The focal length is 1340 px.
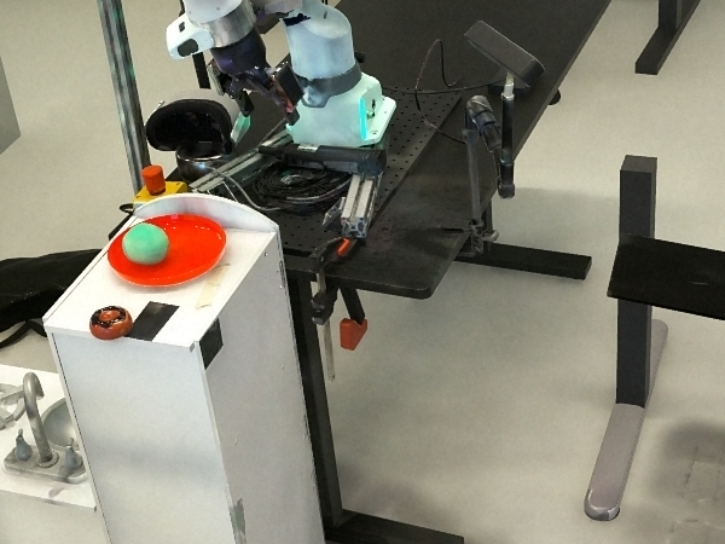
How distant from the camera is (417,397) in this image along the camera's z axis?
3.017 meters

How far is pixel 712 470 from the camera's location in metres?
2.739

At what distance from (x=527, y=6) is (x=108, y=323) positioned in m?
1.485

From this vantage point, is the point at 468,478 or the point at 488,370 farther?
the point at 488,370

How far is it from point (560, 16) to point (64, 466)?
1.460 m

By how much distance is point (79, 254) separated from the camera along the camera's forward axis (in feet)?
11.523

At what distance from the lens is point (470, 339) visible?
3177 mm

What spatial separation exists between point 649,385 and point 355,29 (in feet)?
3.306

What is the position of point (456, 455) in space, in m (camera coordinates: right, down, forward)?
(0.198, 0.387, 2.846)

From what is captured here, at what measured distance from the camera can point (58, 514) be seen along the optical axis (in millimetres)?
2216

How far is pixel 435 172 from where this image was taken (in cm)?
242.2

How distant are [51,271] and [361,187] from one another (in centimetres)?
138.3

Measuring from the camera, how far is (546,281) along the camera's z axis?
3.346 meters

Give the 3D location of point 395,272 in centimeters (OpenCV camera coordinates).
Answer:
(5.3, 0.1, 216.6)

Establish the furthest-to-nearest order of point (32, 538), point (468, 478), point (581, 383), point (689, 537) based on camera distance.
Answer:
point (581, 383) → point (468, 478) → point (689, 537) → point (32, 538)

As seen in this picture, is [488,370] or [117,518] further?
[488,370]

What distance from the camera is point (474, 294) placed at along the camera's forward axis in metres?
3.327
